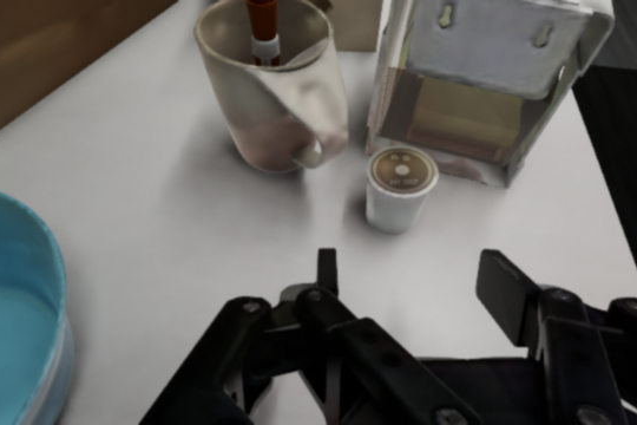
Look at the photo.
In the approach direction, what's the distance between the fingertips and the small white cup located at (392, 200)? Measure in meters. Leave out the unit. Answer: 0.080
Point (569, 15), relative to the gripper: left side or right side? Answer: right
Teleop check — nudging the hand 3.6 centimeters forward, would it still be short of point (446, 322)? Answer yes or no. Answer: Yes
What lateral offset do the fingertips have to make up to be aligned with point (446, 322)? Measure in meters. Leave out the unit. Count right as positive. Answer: 0.041
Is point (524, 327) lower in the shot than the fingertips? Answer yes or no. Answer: Yes
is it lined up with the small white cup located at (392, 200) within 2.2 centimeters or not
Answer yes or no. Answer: Yes
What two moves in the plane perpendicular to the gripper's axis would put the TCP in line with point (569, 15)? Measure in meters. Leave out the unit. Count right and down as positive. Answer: 0.089, -0.108
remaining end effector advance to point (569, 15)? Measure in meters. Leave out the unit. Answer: 0.060
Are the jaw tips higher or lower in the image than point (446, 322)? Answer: Higher
